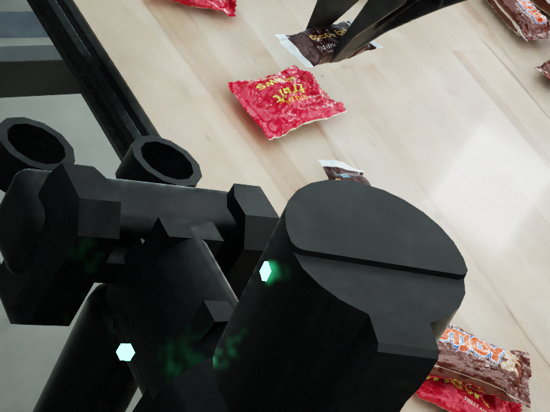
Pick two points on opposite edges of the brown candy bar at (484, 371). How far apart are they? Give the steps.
Real size ~ 3.1 cm
Opposite edges: (478, 391), (493, 344)
Size in pixels = sqrt((493 - 478)**2 + (391 - 344)**2) = 49 px
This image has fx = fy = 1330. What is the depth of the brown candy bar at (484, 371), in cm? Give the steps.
Distance from the camera = focal length * real size / size in pixels = 1330 * 3.1 / 49 = 84.1 cm
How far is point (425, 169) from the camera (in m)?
0.955
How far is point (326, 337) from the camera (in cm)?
36.5
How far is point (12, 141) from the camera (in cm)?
51.5
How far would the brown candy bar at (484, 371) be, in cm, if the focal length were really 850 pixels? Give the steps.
Distance from the camera = focal length * real size / size in pixels = 850 * 3.1 / 49 = 53.8 cm
